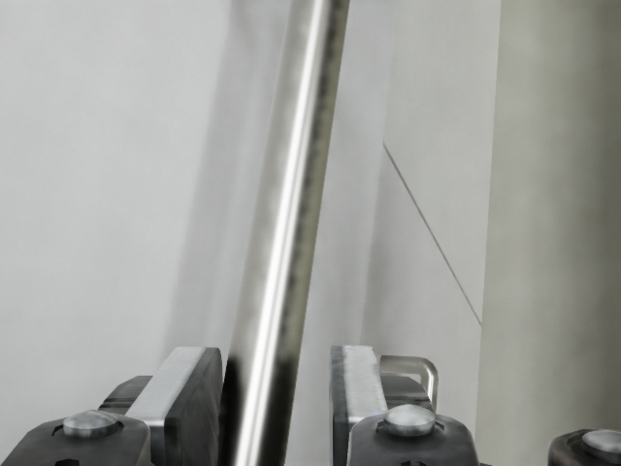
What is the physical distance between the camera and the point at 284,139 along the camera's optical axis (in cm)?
13.7

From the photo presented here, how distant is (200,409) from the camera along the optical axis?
0.346 ft

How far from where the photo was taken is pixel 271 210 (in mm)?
133

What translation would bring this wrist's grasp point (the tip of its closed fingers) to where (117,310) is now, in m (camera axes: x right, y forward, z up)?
(-0.028, 0.018, 0.013)

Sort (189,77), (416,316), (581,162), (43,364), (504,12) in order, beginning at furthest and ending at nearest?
(504,12) > (581,162) > (416,316) > (189,77) > (43,364)

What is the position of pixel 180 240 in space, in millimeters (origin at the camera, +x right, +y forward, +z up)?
(-26, 169, -1)

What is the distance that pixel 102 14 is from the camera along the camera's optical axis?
145 mm

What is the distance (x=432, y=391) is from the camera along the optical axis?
502 mm

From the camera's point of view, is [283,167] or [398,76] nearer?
[283,167]

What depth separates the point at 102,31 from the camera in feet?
0.48

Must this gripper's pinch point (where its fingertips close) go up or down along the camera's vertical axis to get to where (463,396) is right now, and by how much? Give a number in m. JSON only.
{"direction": "down", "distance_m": 0.121}

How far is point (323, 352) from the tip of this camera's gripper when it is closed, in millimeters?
115

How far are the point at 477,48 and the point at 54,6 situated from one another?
76.6 centimetres

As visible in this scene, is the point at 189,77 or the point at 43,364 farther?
the point at 189,77

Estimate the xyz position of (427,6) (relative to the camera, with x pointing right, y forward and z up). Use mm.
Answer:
(89, 648, 173)

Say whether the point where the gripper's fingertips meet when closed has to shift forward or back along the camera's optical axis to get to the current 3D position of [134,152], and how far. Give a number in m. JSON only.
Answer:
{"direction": "forward", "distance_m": 0.023}

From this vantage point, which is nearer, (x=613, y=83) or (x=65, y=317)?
(x=65, y=317)

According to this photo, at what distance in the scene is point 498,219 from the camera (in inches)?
40.02

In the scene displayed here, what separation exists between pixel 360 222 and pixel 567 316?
723 millimetres

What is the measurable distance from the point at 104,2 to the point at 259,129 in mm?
65

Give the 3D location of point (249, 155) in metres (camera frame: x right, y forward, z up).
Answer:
(-0.014, 0.200, 0.018)

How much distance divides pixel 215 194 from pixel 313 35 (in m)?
0.05

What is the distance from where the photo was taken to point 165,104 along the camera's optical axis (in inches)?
6.47

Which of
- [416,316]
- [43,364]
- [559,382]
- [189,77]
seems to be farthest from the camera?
[559,382]

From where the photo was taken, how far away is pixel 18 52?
0.412 ft

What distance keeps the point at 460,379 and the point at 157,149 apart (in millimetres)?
632

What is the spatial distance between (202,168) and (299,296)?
58mm
